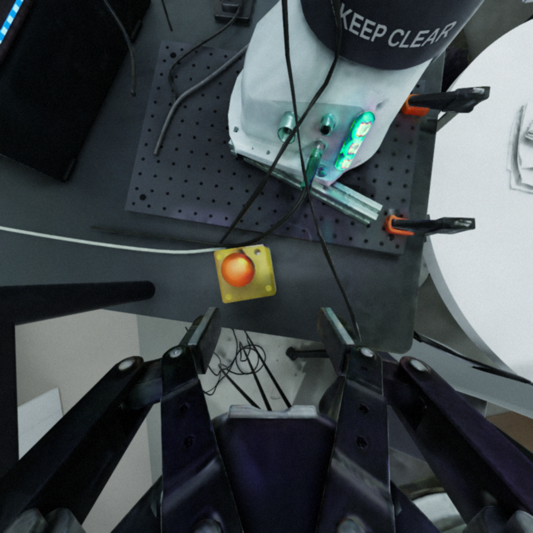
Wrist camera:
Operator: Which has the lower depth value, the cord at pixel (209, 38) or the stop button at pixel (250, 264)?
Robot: The stop button.
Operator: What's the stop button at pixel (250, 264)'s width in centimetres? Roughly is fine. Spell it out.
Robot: Seven centimetres.
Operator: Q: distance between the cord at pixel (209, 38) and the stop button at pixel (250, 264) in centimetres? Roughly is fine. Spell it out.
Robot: Forty centimetres.
